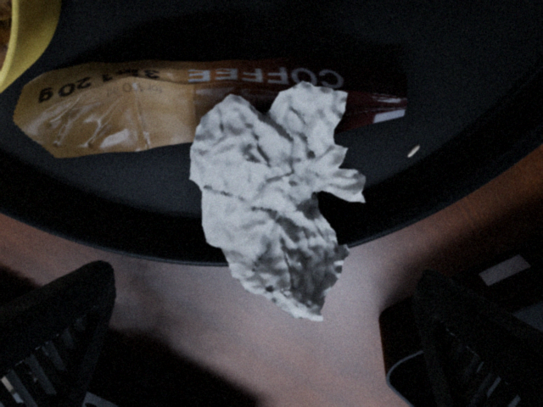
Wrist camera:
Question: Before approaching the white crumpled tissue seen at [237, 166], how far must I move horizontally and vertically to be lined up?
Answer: 1.2 cm to the left, 1.6 cm up

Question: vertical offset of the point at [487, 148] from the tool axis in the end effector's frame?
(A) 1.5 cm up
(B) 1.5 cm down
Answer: A

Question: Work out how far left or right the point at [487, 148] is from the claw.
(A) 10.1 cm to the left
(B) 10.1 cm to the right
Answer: B

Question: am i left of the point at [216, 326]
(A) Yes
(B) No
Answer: B

